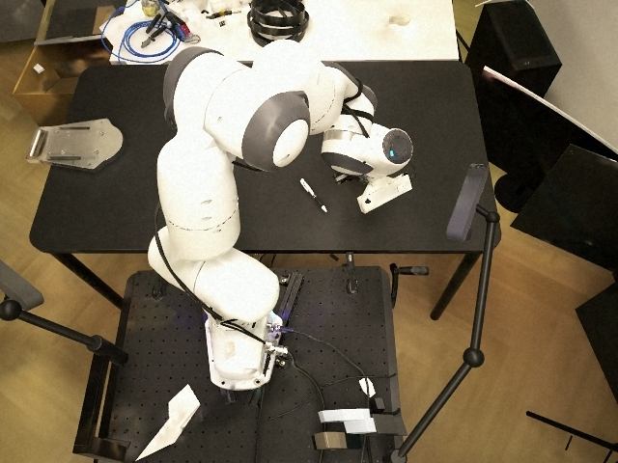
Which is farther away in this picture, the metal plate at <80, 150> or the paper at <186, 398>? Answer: The metal plate lies farther out.
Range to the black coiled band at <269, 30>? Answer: The depth is 161 centimetres.
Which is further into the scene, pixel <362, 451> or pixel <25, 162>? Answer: Pixel <25, 162> is further.
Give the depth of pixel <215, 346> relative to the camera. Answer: It's 105 centimetres away.
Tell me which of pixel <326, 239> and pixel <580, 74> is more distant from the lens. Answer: Pixel <580, 74> is the farther one.
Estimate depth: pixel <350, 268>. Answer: Close to 121 centimetres.
